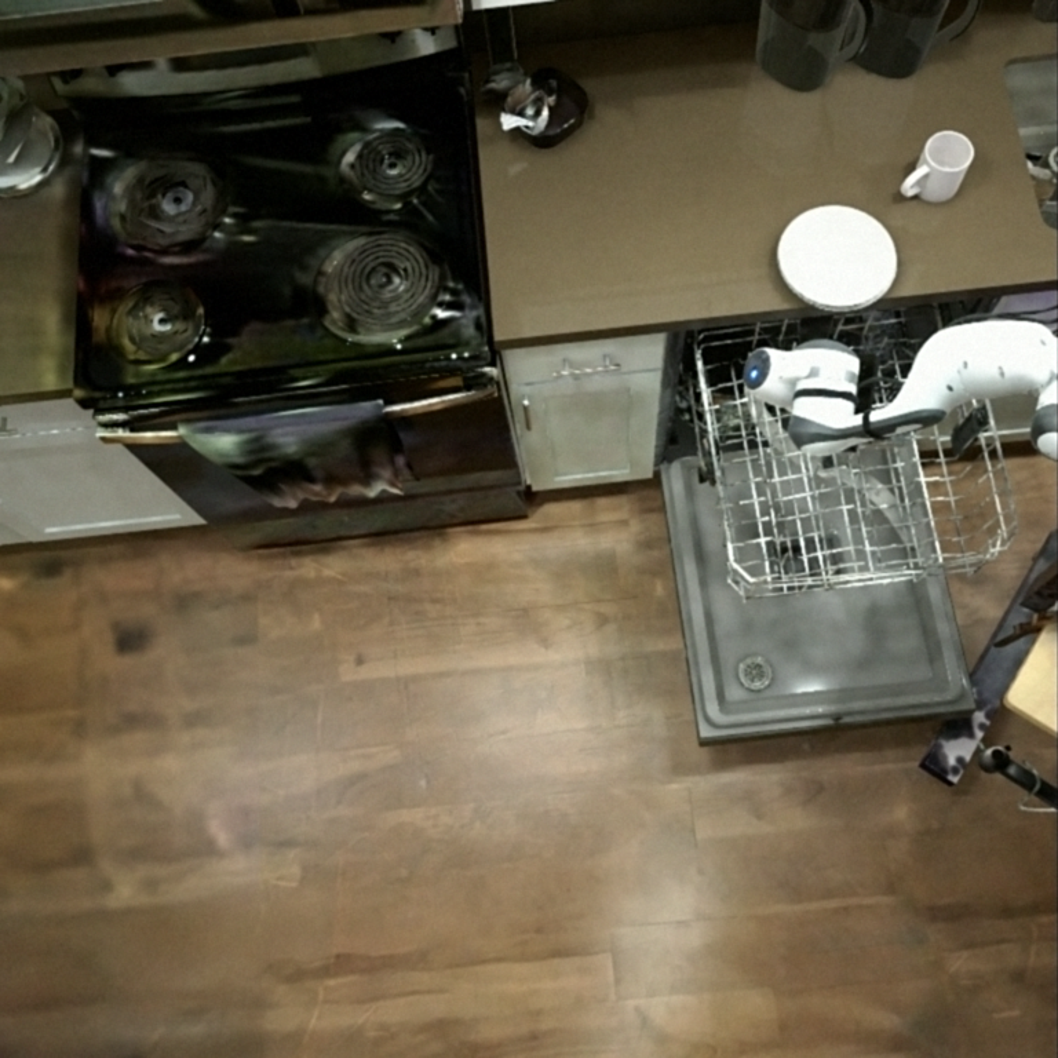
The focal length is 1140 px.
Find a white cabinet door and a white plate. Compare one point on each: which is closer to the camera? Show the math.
White cabinet door: at (568, 436), depth ≈ 249.3 cm
White plate: at (863, 256), depth ≈ 198.9 cm
Compare the depths: 198.9 < 249.3
Answer: white plate
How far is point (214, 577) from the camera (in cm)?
288.4
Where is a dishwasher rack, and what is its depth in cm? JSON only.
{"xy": [772, 430], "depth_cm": 230.2}
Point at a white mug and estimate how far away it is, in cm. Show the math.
Position in the image: (936, 185)
Edges: (920, 157), (961, 181)
Size in the image = √((961 - 920)² + (181 - 157)²) = 48 px
Physical size ≈ 8.4 cm
Depth = focal length · physical size / size in the image = 1140 · 8.4 / 48 = 199.5 cm
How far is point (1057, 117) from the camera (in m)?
2.311
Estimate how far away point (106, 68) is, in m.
2.012
